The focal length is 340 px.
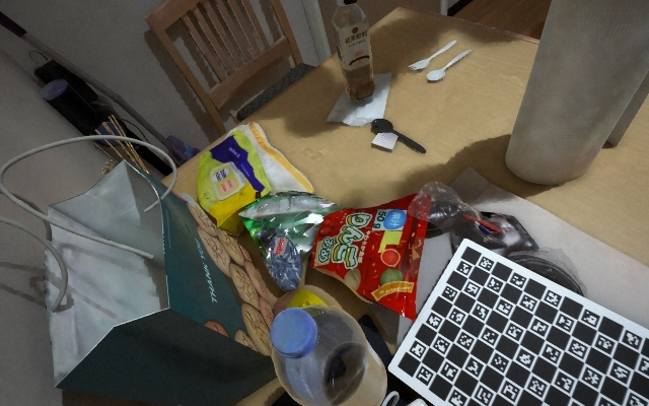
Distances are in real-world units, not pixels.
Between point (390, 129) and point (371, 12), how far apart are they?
136.9cm

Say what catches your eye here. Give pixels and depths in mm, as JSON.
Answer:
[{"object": "green paper bag", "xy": [113, 296], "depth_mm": 372}, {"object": "red snack bag", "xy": [373, 249], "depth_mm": 469}]

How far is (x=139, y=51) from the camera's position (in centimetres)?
119.2

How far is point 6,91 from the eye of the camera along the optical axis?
28.42 inches

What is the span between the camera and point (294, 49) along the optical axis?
4.774ft

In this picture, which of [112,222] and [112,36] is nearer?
[112,222]

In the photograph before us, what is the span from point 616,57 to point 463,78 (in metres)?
0.373

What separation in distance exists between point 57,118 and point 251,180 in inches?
27.80

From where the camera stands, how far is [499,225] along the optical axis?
1.605 feet

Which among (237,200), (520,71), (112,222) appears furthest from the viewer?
(520,71)

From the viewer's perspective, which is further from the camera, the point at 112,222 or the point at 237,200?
the point at 237,200

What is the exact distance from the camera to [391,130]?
2.177 feet

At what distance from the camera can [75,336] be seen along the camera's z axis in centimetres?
28.9

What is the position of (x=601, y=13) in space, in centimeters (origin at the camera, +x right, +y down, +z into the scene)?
(26.8, -18.3, 32.6)

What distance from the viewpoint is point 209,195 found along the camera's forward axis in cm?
64.4

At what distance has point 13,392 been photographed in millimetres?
242

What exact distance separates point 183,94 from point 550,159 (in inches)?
51.85

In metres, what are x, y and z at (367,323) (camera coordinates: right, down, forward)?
(0.060, 0.168, 0.471)
